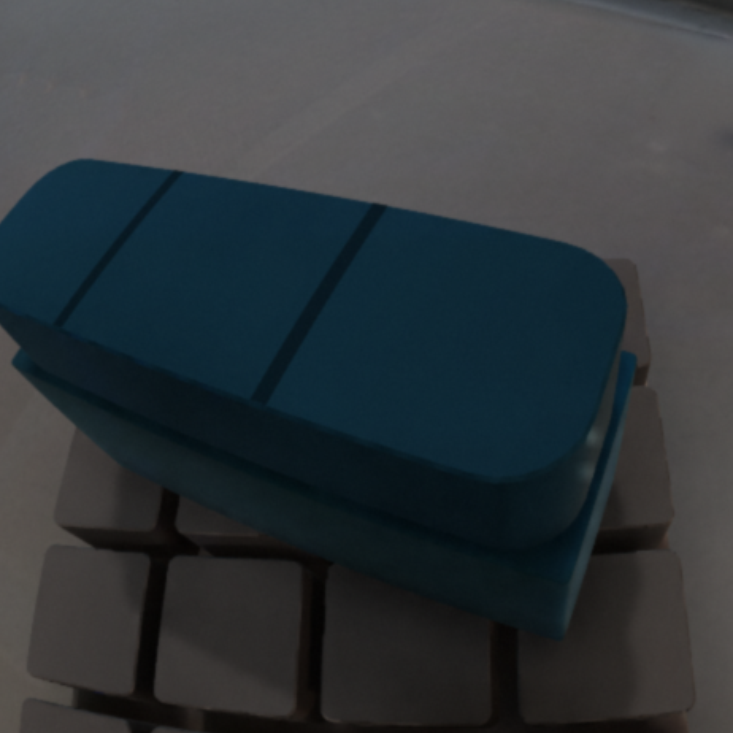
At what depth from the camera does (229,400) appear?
65mm

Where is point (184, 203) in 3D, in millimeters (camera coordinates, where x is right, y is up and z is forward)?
(-24, 20, 83)

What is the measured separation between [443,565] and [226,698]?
5.3 cm

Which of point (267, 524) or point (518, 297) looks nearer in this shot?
point (518, 297)

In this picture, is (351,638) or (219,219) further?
(351,638)

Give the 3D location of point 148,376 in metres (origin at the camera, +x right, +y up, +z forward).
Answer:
(-0.025, -0.001, 0.072)

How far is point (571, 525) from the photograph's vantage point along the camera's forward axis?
0.222ft

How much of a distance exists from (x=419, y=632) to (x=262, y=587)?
29mm

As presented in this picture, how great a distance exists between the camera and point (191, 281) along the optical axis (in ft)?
0.244

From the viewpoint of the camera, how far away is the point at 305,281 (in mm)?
70

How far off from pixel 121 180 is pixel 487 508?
6.9 cm

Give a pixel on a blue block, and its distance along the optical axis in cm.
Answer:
(254, 318), 6.9 cm

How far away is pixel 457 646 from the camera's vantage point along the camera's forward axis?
3.90 inches

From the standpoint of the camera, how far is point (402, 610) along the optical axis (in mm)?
105

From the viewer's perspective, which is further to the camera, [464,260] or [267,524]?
[267,524]

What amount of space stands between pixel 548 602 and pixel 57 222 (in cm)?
8.3

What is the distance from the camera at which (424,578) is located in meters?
0.090

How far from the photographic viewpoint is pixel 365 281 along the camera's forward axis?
2.68 inches
